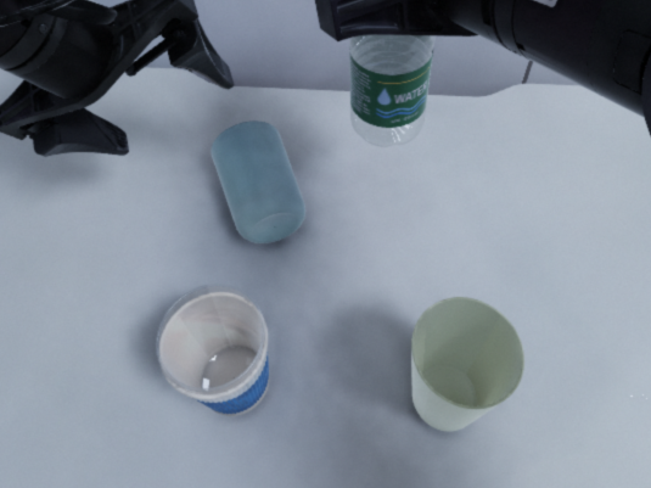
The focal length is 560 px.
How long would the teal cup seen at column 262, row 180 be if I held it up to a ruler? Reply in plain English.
Based on the photo, the length of the teal cup seen at column 262, row 180 is estimated at 11.7cm.
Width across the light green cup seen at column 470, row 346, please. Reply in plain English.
The breadth of the light green cup seen at column 470, row 346 is about 7.3cm.
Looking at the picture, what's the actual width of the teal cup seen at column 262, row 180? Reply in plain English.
The teal cup seen at column 262, row 180 has a width of 6.7cm.
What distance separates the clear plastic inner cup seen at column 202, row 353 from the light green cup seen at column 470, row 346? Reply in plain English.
The actual distance between the clear plastic inner cup seen at column 202, row 353 and the light green cup seen at column 470, row 346 is close to 21.4cm.
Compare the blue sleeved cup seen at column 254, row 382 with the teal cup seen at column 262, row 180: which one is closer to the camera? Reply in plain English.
Between the blue sleeved cup seen at column 254, row 382 and the teal cup seen at column 262, row 180, the one that comes first in depth is the blue sleeved cup.
